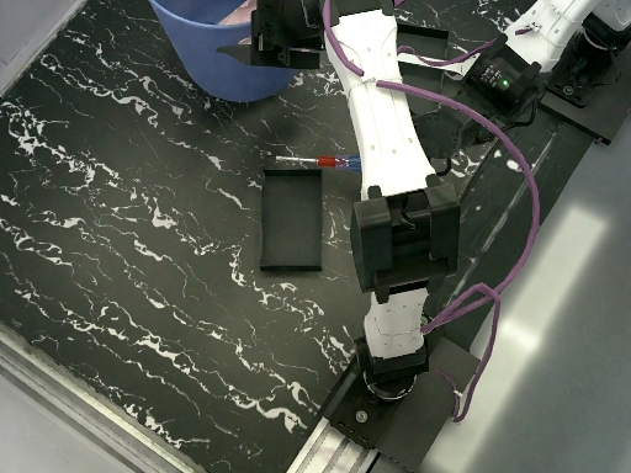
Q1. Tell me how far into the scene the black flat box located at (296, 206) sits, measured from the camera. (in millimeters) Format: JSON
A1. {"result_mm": 1170}

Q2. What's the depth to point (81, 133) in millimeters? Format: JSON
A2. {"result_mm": 1219}

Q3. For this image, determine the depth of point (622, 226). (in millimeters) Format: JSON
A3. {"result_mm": 1152}

